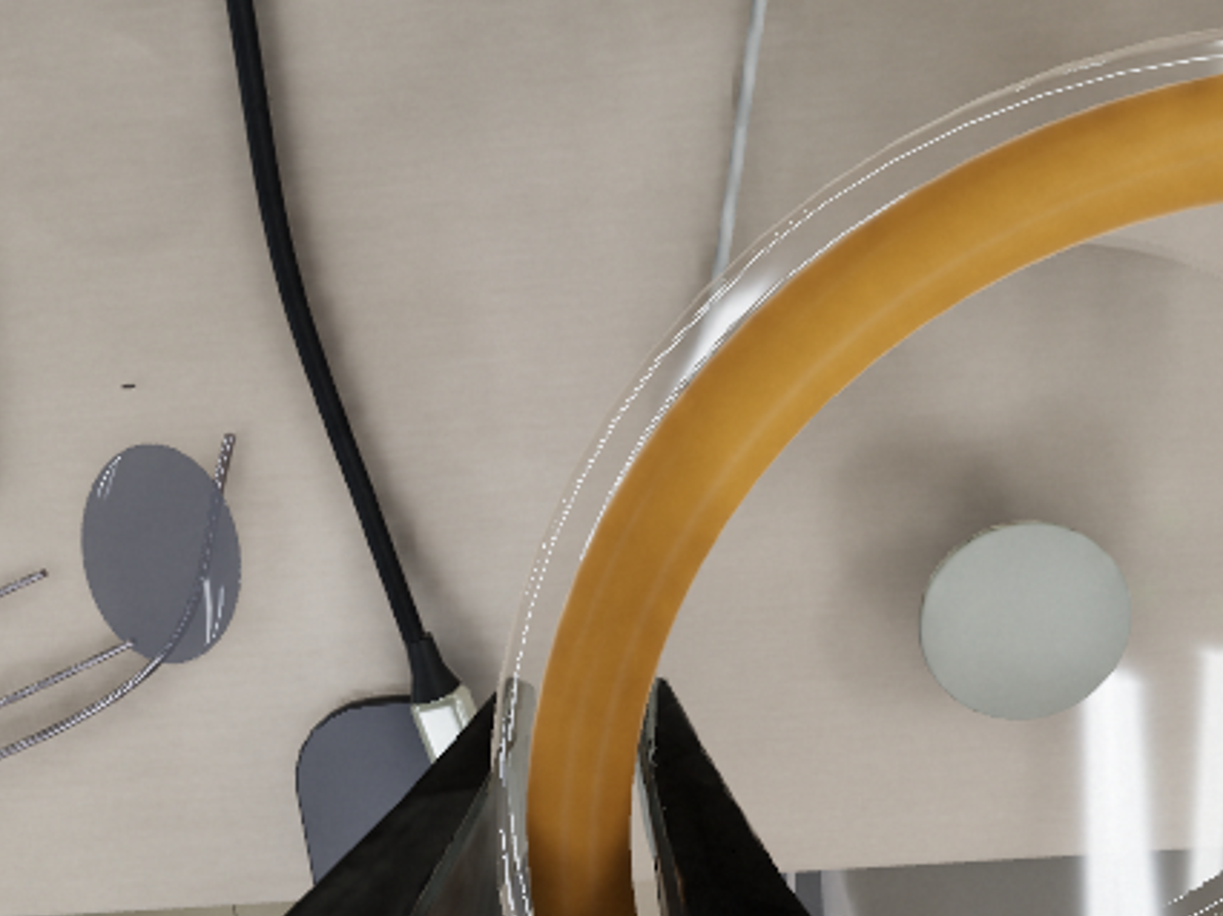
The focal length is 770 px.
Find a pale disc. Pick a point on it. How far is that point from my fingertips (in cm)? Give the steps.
Where the fingertips would meet: pixel (585, 708), depth ~ 10.8 cm
Pale disc: pixel (1040, 650), depth ~ 13.7 cm
Forward = object depth - fingertip depth = 13.7 - 10.8 = 2.9 cm
Right of the fingertips ~ 7.8 cm
Down from the fingertips ~ -0.1 cm
Total distance = sqrt(forward**2 + right**2 + down**2) = sqrt(2.9**2 + 7.8**2 + (-0.1)**2) = 8.3 cm
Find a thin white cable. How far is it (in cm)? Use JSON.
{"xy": [733, 205], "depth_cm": 14.3}
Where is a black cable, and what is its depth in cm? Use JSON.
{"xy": [432, 704], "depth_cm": 15.6}
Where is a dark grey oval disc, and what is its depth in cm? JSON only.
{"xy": [182, 610], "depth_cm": 15.9}
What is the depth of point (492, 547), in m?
0.160
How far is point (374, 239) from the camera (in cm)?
14.9
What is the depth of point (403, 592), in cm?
15.5
